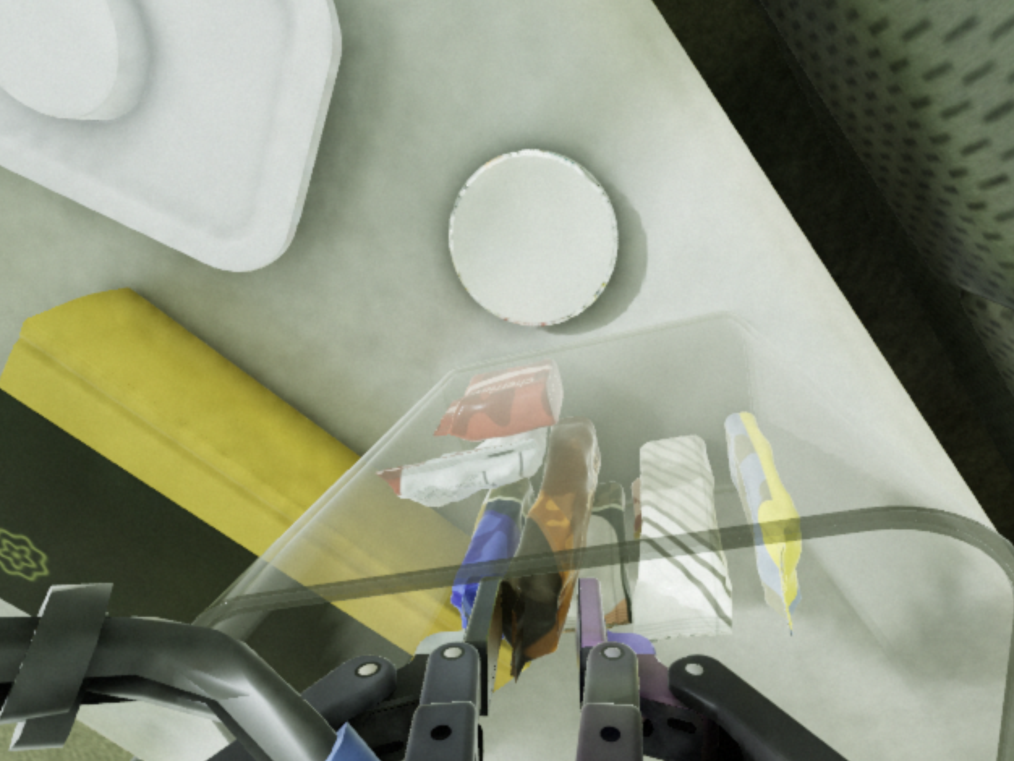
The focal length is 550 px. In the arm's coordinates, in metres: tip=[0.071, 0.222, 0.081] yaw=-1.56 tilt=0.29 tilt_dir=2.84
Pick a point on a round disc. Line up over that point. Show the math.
Round disc: pixel (507, 222)
Where the gripper would land: (563, 466)
Offset right in the picture: about -0.021 m
Offset up in the picture: about 0.109 m
Picture right, in the arm's axes = (cos(yaw), sin(yaw)) = (cos(-1.56), sin(-1.56)) = (0.011, -1.000)
Picture up, in the arm's axes = (-sin(yaw), cos(yaw)) = (1.000, 0.011)
Move = offset right * picture right + offset up * picture up = -0.021 * (0.011, -1.000) + 0.109 * (1.000, 0.011) = (0.109, 0.022) m
Goal = tip + move = (0.071, 0.222) + (0.109, 0.022) = (0.180, 0.244) m
Distance to move = sqrt(0.109^2 + 0.022^2) = 0.111 m
Lined up before the move (within 0.02 m)? 0.111 >= 0.02, so no
